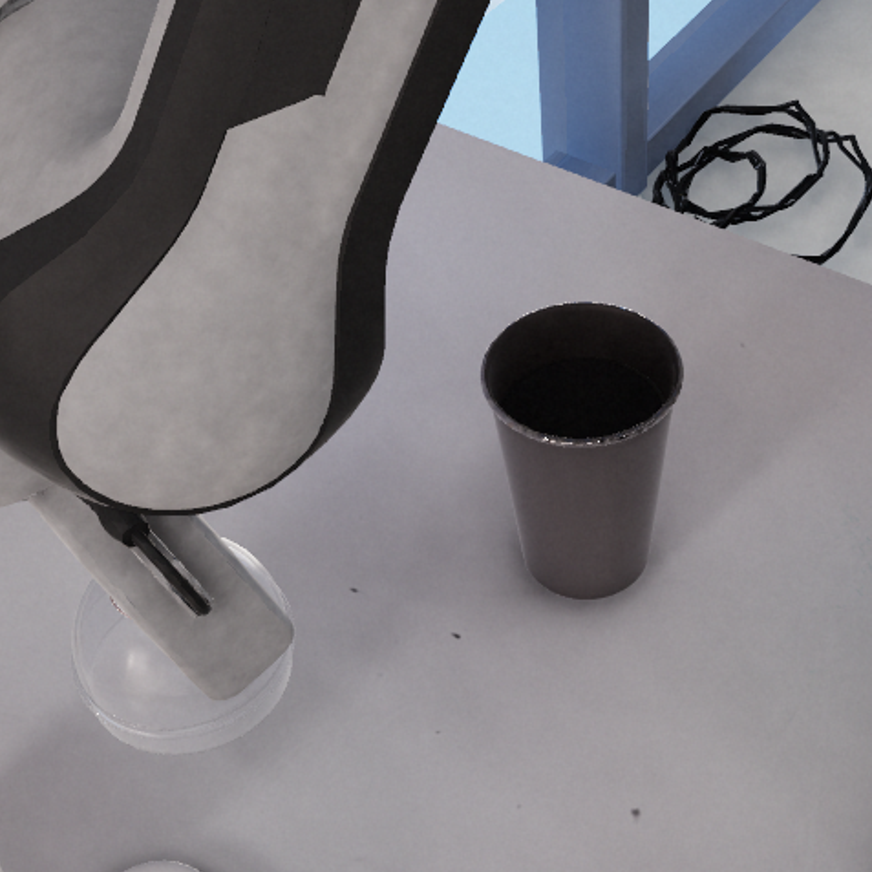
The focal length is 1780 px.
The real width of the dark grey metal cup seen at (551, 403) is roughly 8 cm.
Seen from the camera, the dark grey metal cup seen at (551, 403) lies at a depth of 81 cm.
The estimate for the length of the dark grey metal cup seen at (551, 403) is 14 cm.
